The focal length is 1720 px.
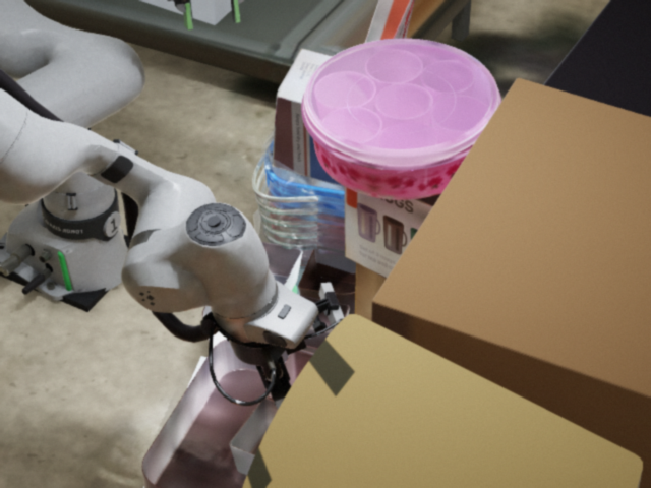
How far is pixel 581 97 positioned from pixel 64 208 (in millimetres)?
852

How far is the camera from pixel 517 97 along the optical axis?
85.33 inches

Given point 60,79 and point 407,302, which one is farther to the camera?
point 60,79

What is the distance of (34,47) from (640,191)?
3.193ft

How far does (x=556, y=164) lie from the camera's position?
206.6 cm

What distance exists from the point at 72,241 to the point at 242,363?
37.1 cm

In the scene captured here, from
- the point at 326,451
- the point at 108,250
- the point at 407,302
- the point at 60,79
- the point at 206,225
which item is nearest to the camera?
the point at 326,451

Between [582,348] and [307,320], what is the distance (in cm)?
40.5

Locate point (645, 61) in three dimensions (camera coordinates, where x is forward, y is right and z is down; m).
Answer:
(2.296, 0.428, -0.244)

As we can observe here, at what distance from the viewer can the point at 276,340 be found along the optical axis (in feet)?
6.908

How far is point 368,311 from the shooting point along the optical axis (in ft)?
8.025

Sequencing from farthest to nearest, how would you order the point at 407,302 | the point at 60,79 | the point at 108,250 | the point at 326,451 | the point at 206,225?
the point at 108,250 > the point at 60,79 > the point at 206,225 > the point at 407,302 > the point at 326,451

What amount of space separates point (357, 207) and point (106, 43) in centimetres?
51.2

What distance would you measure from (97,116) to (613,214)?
0.863 m

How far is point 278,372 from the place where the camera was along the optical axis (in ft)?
7.154

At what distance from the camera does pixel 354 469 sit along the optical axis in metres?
1.702

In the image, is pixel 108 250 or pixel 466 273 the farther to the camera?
pixel 108 250

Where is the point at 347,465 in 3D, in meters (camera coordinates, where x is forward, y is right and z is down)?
(1.706, 0.022, 0.220)

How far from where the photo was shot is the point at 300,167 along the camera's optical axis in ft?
8.328

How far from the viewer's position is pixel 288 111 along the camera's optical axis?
2.470 meters

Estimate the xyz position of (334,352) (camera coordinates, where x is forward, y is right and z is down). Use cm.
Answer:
(182.4, 0.9, 11.5)

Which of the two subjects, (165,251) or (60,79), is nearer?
(165,251)

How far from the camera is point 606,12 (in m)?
2.383
